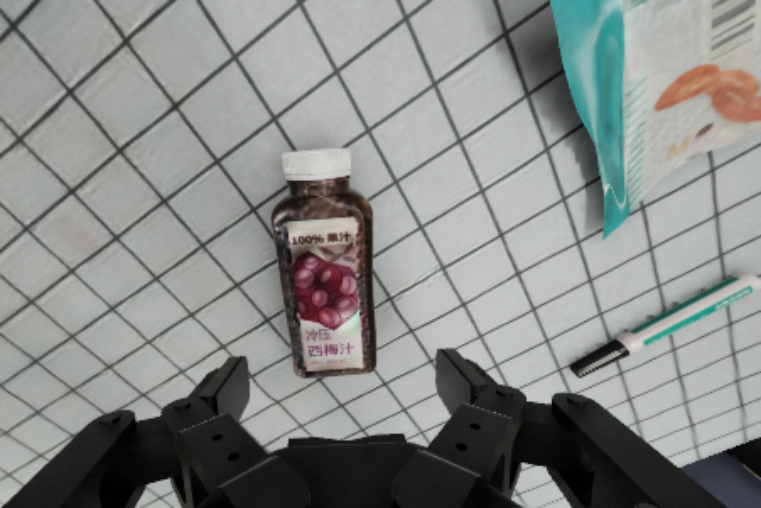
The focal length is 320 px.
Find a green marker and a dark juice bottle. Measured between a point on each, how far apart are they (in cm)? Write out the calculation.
Green marker: at (721, 292), depth ≈ 25.6 cm
Dark juice bottle: at (329, 233), depth ≈ 19.6 cm
Difference across the image ≈ 31.2 cm
Depth difference = 25.6 - 19.6 = 6.0 cm
Straight-line distance = √(difference across the image² + depth difference²) = √(31.2² + 6.0²) = 31.8 cm
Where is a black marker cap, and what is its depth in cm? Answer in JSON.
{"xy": [581, 365], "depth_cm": 28.3}
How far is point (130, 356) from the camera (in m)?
0.277
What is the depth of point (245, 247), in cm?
23.9
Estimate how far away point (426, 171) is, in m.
0.221
